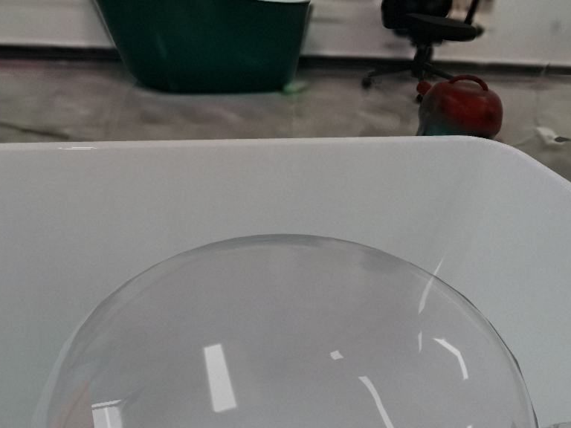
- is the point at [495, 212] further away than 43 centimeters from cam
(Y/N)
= Y.
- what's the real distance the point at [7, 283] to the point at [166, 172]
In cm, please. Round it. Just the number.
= 32
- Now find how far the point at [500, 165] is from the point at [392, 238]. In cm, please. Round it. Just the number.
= 25
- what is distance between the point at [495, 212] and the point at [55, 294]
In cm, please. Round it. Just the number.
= 81
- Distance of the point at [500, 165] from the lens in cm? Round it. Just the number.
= 96
